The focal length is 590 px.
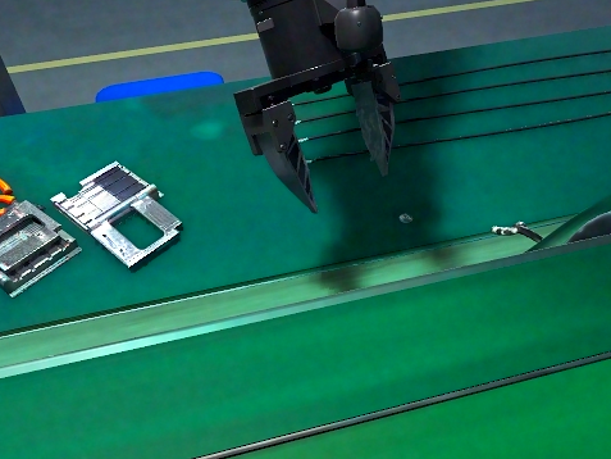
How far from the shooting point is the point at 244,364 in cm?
38.3

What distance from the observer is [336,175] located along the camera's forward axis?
0.65 metres

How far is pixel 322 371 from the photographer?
0.38 m

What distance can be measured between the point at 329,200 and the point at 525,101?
0.30 m

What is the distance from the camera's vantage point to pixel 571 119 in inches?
27.28

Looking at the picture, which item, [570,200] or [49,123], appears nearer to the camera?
[570,200]

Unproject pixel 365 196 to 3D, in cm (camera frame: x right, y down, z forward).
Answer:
(6.4, -3.4, 61.9)

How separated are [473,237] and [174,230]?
0.29 meters

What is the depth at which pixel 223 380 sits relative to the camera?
0.38 m

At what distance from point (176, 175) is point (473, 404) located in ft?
1.38

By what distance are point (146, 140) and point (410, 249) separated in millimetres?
343

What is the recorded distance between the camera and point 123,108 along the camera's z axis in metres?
0.75

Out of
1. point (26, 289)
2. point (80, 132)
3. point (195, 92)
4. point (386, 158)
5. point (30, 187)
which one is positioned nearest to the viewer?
point (386, 158)

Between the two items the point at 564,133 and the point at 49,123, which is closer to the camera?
the point at 564,133

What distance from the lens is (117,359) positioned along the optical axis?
0.39 meters

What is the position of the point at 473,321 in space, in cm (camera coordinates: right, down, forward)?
(11.5, 6.3, 39.8)

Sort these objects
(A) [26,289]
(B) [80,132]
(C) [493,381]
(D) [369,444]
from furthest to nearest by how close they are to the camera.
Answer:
(B) [80,132] > (A) [26,289] > (C) [493,381] > (D) [369,444]

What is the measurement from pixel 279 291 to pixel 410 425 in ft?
0.70

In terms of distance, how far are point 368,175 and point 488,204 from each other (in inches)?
5.18

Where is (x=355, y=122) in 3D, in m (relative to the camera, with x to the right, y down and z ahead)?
(0.061, -0.130, 0.713)

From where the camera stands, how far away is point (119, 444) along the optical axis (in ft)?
1.15

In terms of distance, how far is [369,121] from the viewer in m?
0.50

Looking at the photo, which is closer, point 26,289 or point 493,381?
point 493,381
